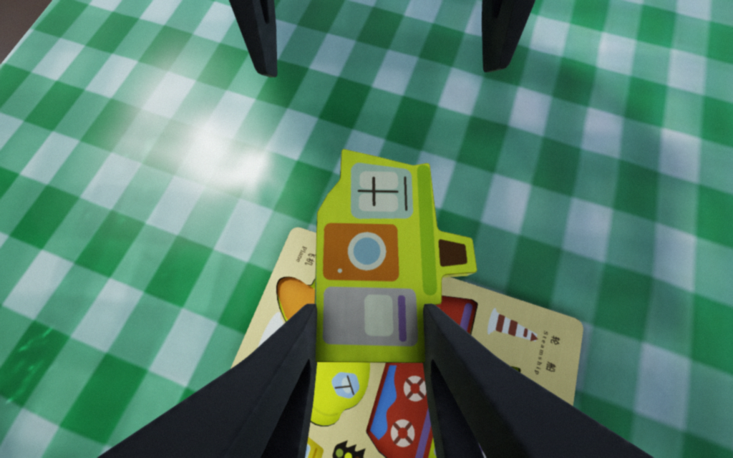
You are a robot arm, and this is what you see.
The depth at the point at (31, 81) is twenty-five centimetres.
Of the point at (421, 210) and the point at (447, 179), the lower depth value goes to the point at (421, 210).
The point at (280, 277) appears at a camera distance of nineteen centimetres.
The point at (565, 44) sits twenty-five centimetres from the camera.
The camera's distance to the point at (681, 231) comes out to twenty centimetres.
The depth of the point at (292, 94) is twenty-four centimetres.
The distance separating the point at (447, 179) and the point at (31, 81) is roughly thirty-two centimetres.
